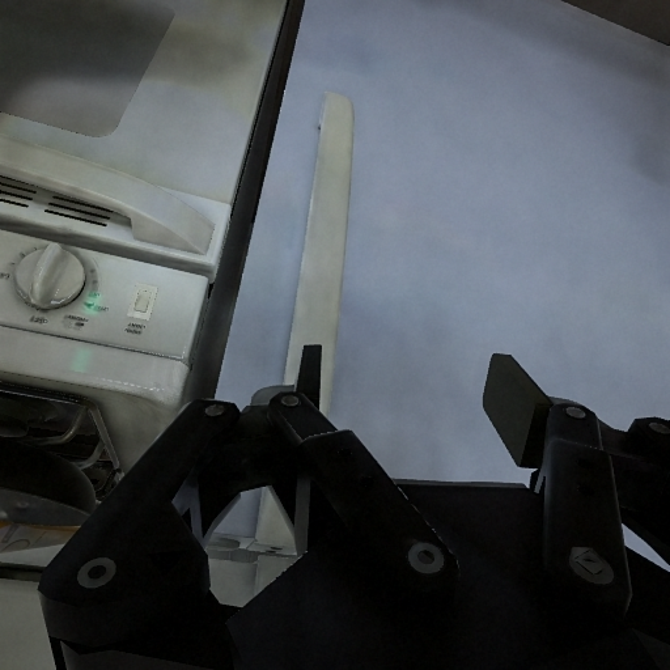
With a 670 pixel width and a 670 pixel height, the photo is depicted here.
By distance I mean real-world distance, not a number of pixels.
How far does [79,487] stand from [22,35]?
47.6 cm

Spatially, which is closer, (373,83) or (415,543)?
(415,543)

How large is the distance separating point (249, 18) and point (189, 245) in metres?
0.424

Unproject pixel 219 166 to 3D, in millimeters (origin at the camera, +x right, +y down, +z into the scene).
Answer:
(-121, -175, 488)

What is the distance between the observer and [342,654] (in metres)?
0.062

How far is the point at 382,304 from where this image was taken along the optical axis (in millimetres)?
364

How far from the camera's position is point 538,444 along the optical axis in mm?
134

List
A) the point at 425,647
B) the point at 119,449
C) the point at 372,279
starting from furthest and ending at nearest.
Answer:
the point at 119,449 → the point at 372,279 → the point at 425,647

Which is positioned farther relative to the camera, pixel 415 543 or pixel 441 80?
pixel 441 80

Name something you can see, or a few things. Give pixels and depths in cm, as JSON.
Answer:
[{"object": "burner knob", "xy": [51, 272], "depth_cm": 36.2}, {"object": "grate", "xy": [39, 442], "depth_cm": 40.6}]

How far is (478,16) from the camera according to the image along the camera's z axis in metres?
0.687

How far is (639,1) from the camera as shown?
35.62 inches

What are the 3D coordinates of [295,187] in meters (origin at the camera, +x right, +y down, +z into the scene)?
(-0.034, -0.126, 0.400)

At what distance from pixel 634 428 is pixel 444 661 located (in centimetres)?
8.4

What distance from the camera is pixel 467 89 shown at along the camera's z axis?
1.867ft

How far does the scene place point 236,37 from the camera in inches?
24.18

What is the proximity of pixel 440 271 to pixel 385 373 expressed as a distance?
0.389ft

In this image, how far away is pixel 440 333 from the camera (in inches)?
14.42
